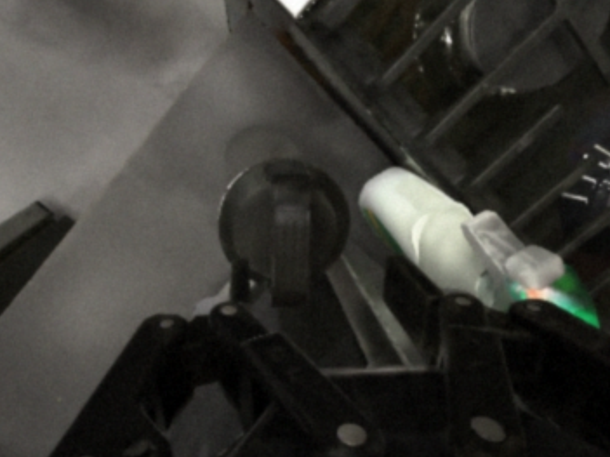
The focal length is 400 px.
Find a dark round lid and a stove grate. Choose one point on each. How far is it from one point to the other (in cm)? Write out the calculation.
Dark round lid: at (299, 209), depth ~ 18.5 cm
Stove grate: at (398, 117), depth ~ 33.2 cm
Gap across the image ~ 13.6 cm
Depth gap = 33.2 - 18.5 = 14.7 cm
Distance = sqrt(gap across the image**2 + depth gap**2) = sqrt(13.6**2 + 14.7**2) = 20.0 cm
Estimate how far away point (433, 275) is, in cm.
29.8
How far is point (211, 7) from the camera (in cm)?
110.2
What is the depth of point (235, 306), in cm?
12.4
